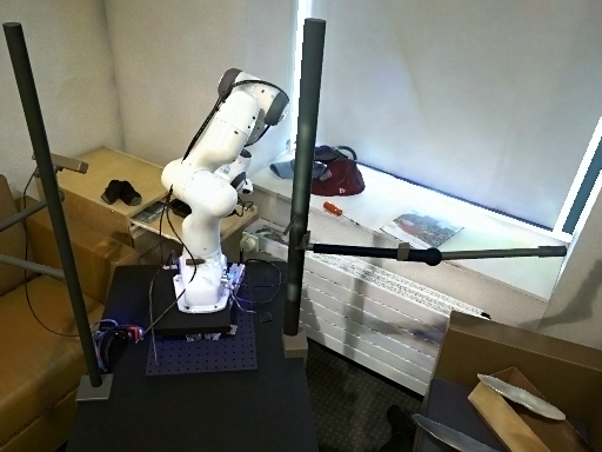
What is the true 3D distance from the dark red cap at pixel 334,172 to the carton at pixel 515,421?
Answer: It comes to 3.9 feet.
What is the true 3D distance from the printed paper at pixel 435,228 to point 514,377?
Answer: It comes to 2.0 feet.
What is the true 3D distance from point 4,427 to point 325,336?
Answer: It comes to 4.1 feet.
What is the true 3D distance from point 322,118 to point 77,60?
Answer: It comes to 3.7 feet.
